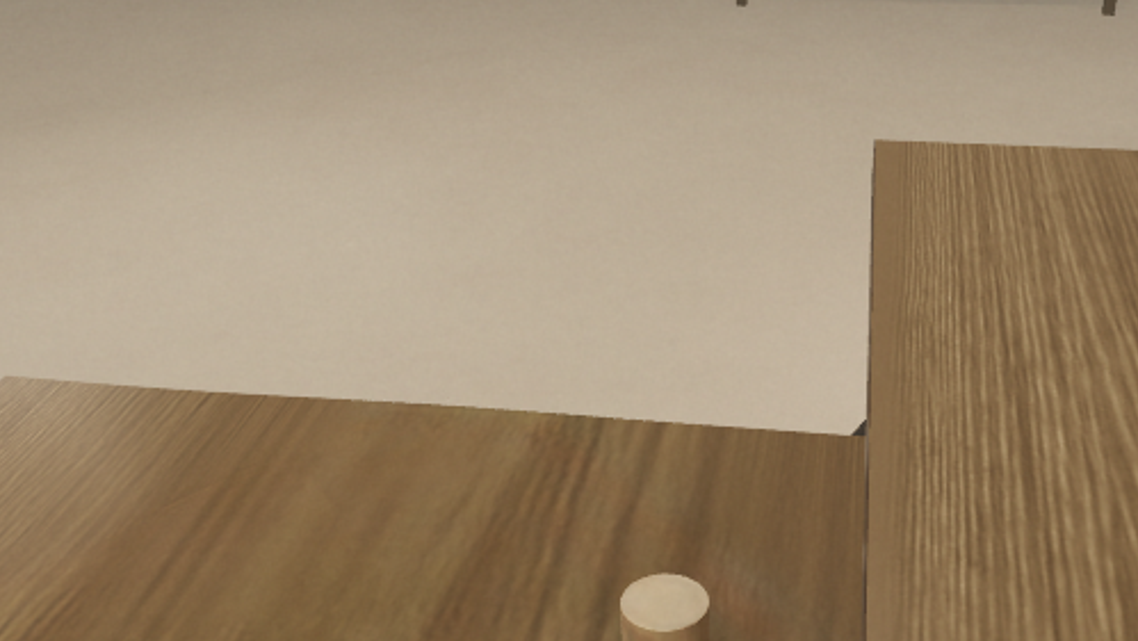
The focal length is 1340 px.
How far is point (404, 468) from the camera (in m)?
0.550
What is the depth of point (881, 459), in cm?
31.8
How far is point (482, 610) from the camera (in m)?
0.474
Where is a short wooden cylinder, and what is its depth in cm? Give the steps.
Location: (648, 621)
Endpoints: (622, 637), (708, 637)
Apparent span = 708 - 622 = 86 px
Actual span ≈ 2.7 cm
Depth = focal length × actual span / apparent span = 1340 × 2.7 / 86 = 42.1 cm
